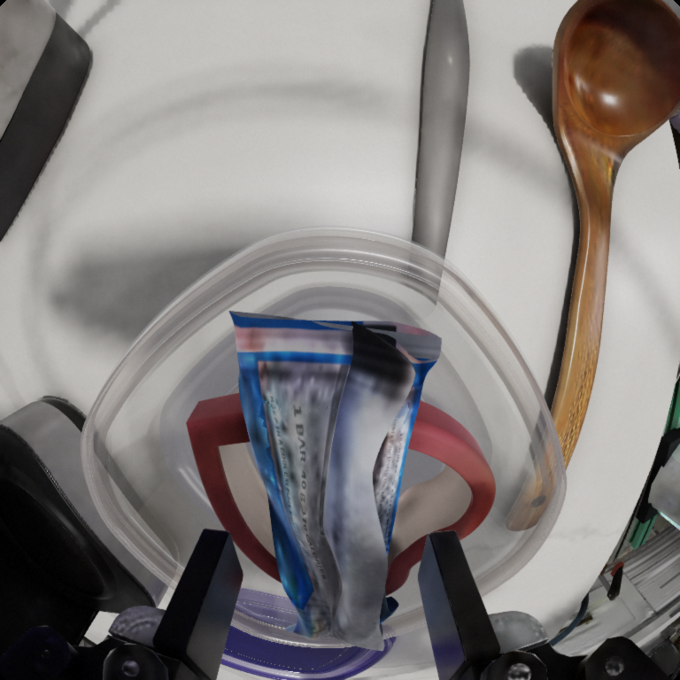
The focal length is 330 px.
Depth of the blue packet near x=331, y=431 from the viewer?
=> 2.9 in
Distance from camera to the point at x=73, y=357 minus distance to the point at x=267, y=469: what is it?
=> 2.1 in
I need to know if the point at x=444, y=461 is closer than 7 in to the camera. Yes or no?
=> yes
Please give distance of the point at x=196, y=13 from the metal utensil near x=432, y=224.
=> 6.4 in
Tell me the distance from the camera to the point at x=271, y=174.
=> 4.6 in
How far back from the lens is the brown wooden spoon near x=598, y=99?
=> 3.7 in
Tell me which of the point at x=196, y=13 and the point at x=427, y=352 is more distant from the lens.
=> the point at x=196, y=13
At what distance from the camera does the metal utensil near x=432, y=224 appear?
=> 4.6 in
